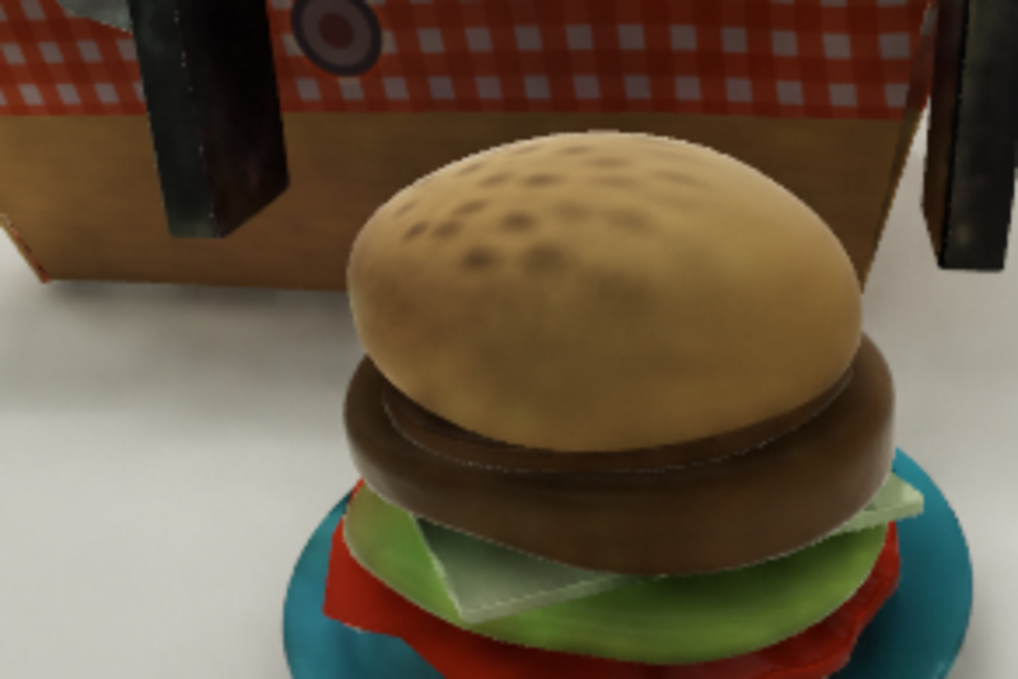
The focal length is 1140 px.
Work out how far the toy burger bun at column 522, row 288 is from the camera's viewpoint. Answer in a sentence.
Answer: It's roughly 4.9 inches from the lens.
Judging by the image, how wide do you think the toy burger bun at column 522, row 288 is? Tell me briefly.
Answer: 2.4 inches wide.
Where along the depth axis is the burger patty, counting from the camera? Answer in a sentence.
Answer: I'd say 4.9 inches.
